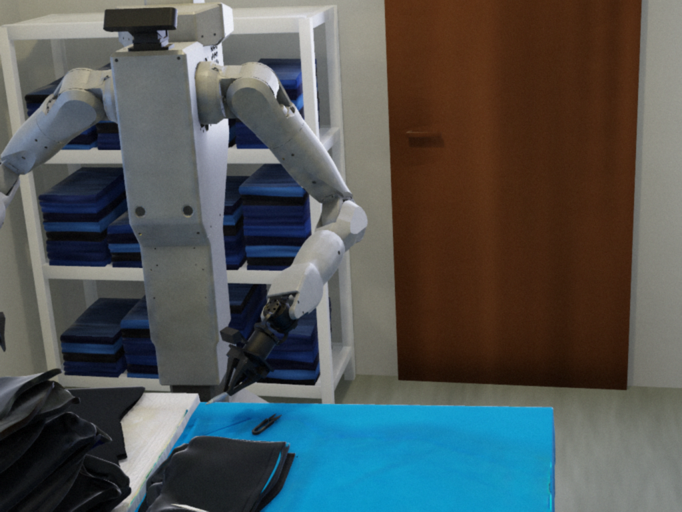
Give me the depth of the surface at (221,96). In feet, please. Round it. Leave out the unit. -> 9
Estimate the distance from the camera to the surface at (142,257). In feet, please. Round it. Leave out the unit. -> 9
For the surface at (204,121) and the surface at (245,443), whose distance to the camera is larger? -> surface at (204,121)
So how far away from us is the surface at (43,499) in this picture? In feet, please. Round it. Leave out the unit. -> 6
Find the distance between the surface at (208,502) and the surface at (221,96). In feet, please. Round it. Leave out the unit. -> 3
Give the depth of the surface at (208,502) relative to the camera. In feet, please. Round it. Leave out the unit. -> 7
